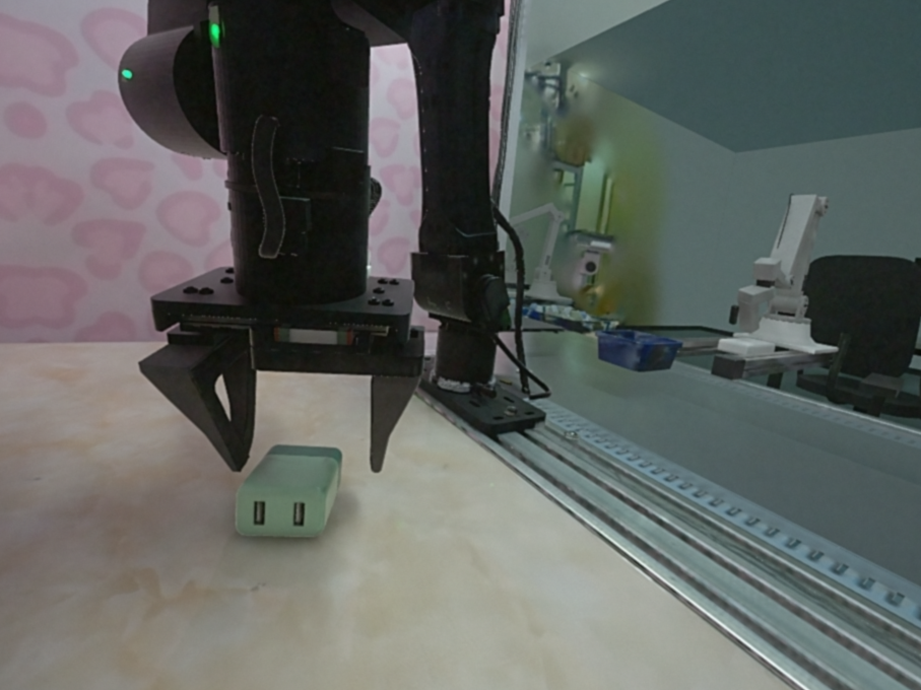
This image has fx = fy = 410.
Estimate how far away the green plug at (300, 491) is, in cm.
20.7
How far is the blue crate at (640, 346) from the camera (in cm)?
63.6
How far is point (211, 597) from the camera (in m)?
0.163
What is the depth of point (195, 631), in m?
0.148
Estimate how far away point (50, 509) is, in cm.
19.9
